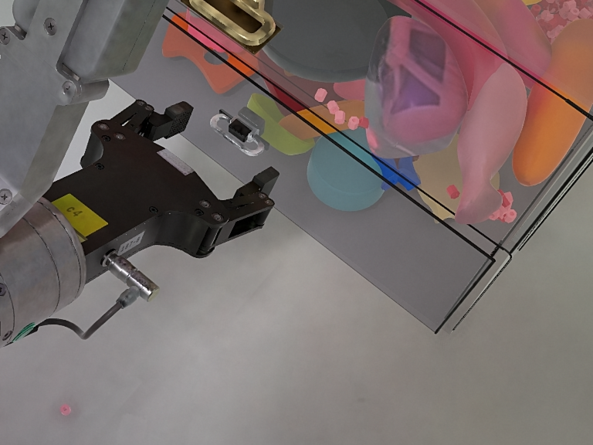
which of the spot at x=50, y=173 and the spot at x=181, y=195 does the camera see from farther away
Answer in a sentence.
The spot at x=181, y=195 is farther.

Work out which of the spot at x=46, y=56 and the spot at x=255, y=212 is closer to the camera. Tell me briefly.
The spot at x=46, y=56, I think.

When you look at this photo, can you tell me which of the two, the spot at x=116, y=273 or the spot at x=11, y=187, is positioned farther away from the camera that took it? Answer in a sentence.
The spot at x=116, y=273 is further away.

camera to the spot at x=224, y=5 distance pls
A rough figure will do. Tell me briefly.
Around 15 inches.

